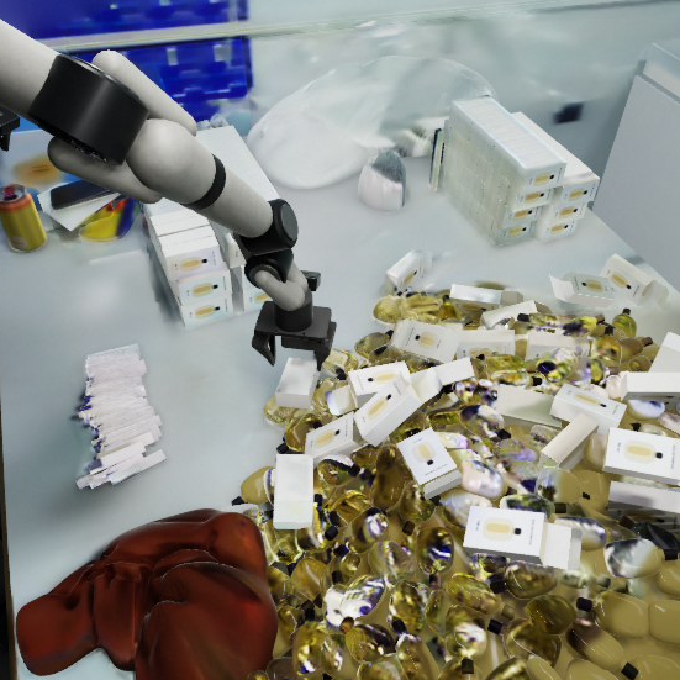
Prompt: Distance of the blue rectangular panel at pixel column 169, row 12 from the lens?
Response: 147.2 cm

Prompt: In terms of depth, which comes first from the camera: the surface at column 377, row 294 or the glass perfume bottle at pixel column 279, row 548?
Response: the glass perfume bottle at pixel column 279, row 548

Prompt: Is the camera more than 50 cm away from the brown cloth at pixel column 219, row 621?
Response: yes

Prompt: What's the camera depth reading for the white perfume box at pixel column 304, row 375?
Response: 107.7 cm

